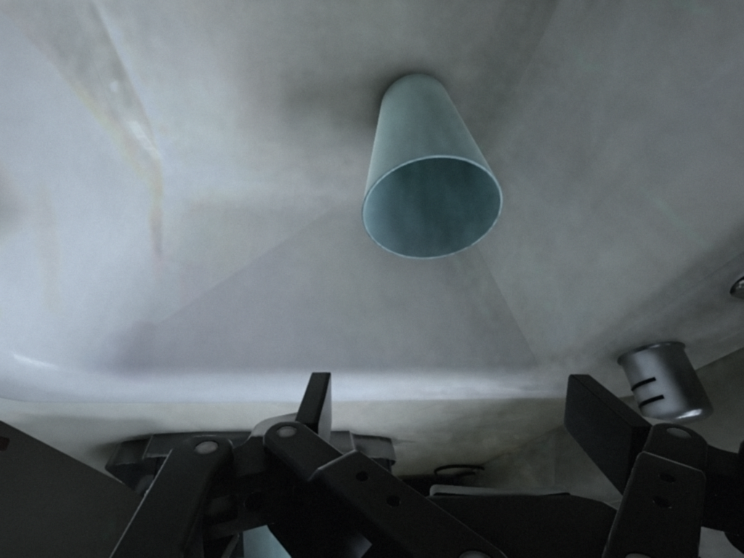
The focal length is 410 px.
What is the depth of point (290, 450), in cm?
9.8
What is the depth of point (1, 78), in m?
0.223
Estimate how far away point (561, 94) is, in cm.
28.8
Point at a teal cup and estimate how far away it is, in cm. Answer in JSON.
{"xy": [430, 168], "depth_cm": 34.1}
